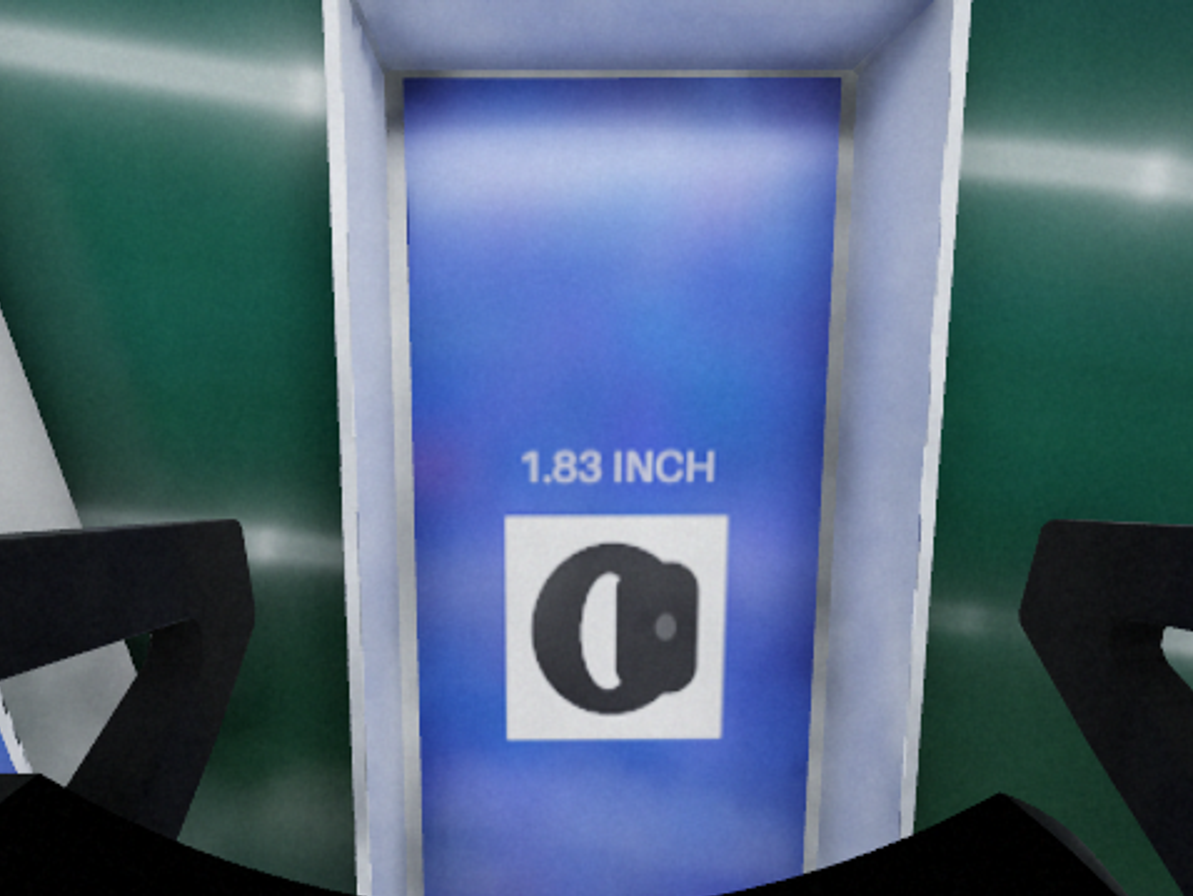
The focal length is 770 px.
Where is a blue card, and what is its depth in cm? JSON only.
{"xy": [572, 325], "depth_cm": 10.9}
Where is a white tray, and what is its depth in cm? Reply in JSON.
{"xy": [862, 572], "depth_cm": 10.6}
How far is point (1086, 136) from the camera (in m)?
0.110
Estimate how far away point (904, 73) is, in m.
0.093
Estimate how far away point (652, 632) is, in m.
0.116
